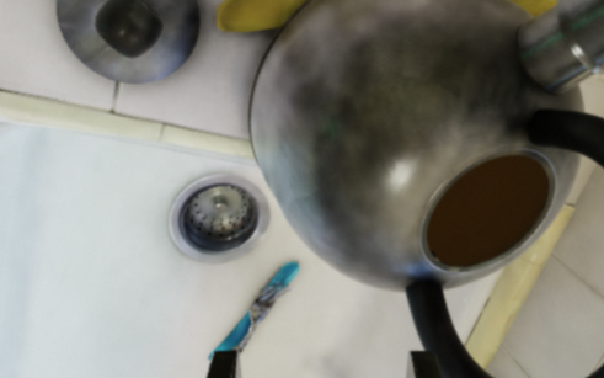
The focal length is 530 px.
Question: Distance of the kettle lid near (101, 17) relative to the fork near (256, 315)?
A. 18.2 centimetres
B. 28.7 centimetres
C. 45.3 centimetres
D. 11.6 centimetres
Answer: C. 45.3 centimetres

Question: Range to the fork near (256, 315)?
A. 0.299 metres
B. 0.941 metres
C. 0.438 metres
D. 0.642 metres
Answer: D. 0.642 metres

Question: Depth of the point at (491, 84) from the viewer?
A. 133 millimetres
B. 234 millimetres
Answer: B. 234 millimetres

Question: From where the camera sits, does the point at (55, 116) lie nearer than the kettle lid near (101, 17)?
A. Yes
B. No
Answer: B. No

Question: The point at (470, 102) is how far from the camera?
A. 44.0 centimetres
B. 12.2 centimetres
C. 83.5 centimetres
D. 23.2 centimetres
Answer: D. 23.2 centimetres

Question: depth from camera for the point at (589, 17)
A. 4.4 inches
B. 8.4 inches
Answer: B. 8.4 inches

